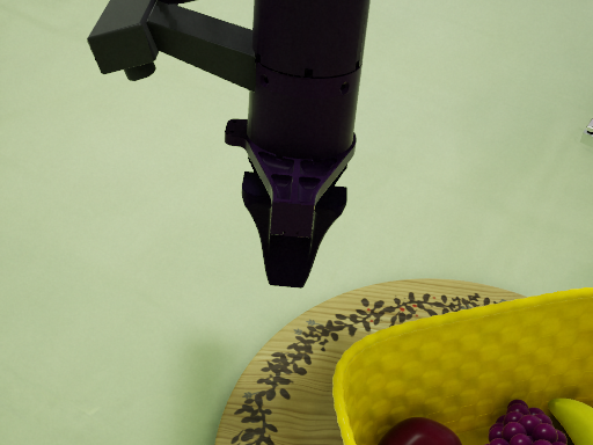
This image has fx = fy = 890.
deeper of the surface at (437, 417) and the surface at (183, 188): The surface at (183, 188).
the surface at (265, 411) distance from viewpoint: 59 centimeters.
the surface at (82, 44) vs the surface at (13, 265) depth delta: 20 centimeters.
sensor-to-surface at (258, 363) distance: 62 centimeters.
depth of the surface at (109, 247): 70 centimeters.
